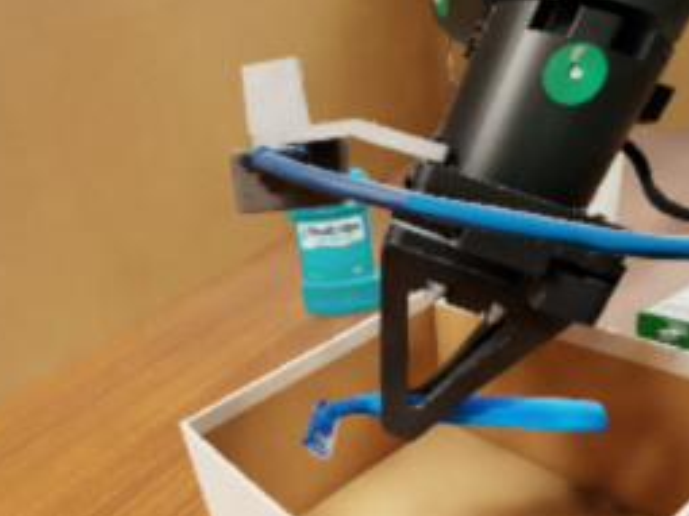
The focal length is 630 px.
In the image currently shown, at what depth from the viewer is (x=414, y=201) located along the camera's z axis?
6.63 inches

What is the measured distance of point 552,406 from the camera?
25.4cm

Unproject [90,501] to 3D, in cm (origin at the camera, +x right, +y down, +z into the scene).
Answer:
(-17.8, 17.0, 39.3)

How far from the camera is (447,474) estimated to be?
0.385 meters

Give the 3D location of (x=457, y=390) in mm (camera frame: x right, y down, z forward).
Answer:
(40, 52, 246)

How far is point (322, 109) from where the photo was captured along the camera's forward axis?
34.80 inches

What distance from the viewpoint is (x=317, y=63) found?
34.07 inches

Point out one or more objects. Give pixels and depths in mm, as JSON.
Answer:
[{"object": "blue razor", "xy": [557, 411], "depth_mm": 253}]

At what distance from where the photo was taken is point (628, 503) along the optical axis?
34.8 cm

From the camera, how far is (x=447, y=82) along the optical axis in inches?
45.09

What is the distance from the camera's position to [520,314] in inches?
8.99
